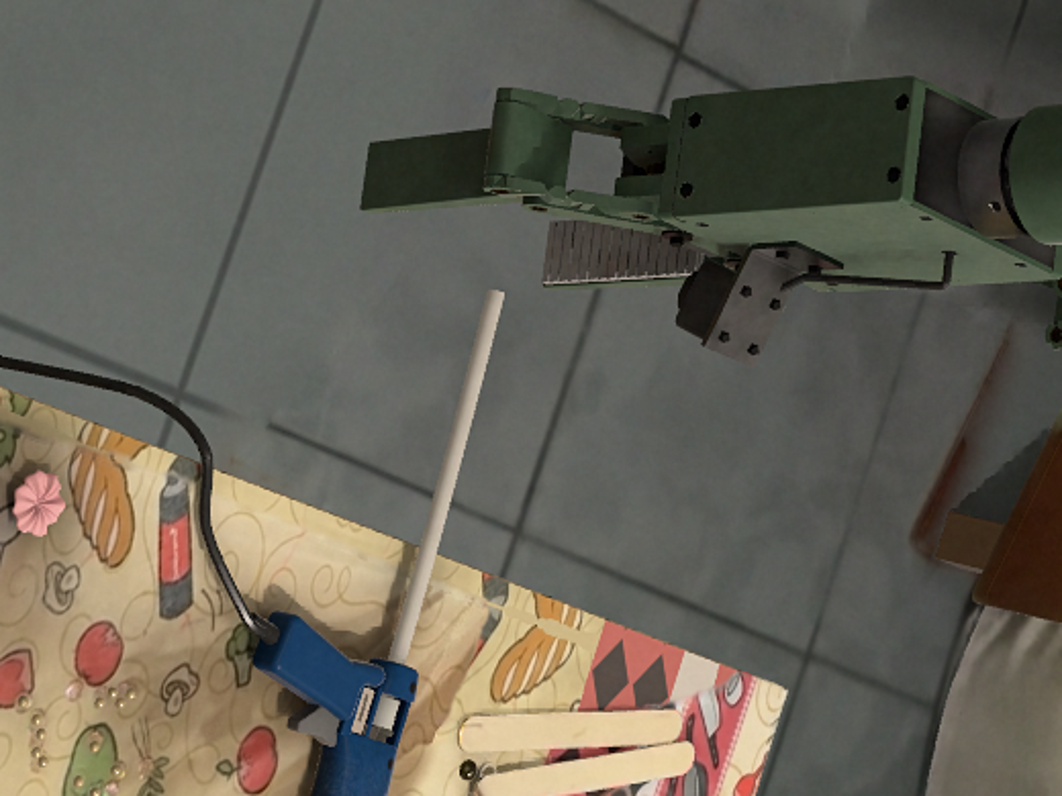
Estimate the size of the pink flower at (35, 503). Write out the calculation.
True size ≈ 2.3 cm
Edge pixels: (18, 529), (56, 475)
Size in the image = sqrt((56 - 18)^2 + (529 - 475)^2) = 66 px
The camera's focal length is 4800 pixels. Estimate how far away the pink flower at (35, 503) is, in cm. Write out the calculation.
Distance from the camera = focal length * true size / size in the image = 4800 * 2.3 / 66 = 167.3 cm
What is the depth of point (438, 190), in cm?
155.4
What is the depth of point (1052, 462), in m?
2.900
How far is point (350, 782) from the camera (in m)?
1.833
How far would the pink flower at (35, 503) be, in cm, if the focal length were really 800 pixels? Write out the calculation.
Distance from the camera = focal length * true size / size in the image = 800 * 2.3 / 66 = 27.9 cm
